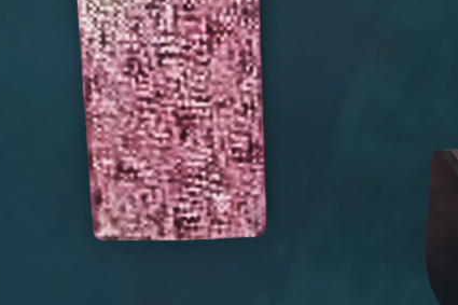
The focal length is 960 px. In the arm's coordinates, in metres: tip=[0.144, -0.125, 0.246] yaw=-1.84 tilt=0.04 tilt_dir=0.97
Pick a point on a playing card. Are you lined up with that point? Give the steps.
Playing card: pixel (190, 174)
Spot straight below the gripper: (204, 9)
Error right in the image ≈ -0.005 m
Error up in the image ≈ -0.054 m
Image right, in the arm's axes = (cos(yaw), sin(yaw)) = (cos(-1.84), sin(-1.84)) = (-0.266, -0.964)
Image up, in the arm's axes = (-sin(yaw), cos(yaw)) = (0.964, -0.266)
Move = error right · image right + error up · image up = -0.005 · (-0.266, -0.964) + (-0.054) · (0.964, -0.266) = (-0.051, 0.019) m
Target = tip + move = (0.144, -0.125) + (-0.051, 0.019) = (0.093, -0.106) m
Distance to move = √((-0.051)² + 0.019²) = 0.054 m
Lined up (within 0.02 m)? 0.054 ≥ 0.02, so no
